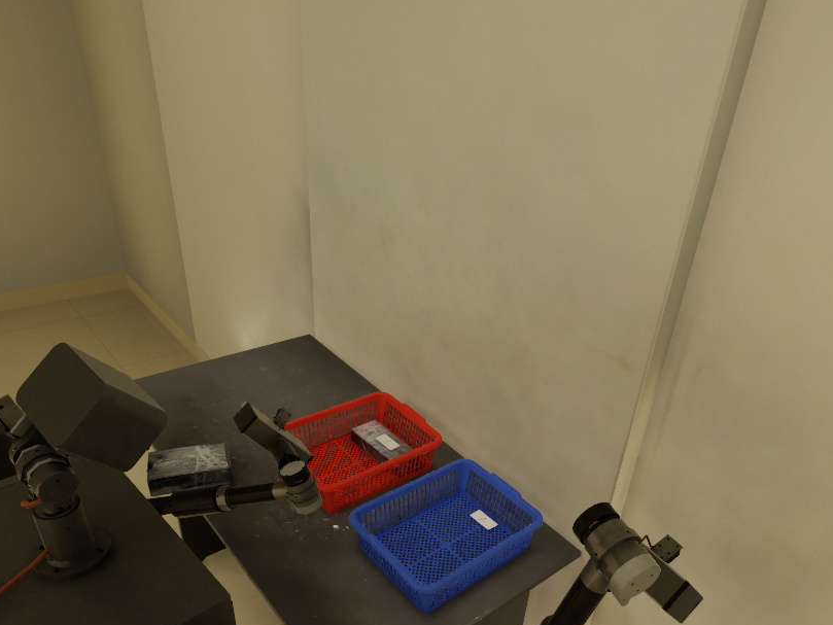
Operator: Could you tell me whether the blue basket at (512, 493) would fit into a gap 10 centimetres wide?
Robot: no
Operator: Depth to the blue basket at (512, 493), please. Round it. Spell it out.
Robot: one hundred forty-seven centimetres
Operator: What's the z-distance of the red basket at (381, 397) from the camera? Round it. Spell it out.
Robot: one hundred seventy-five centimetres
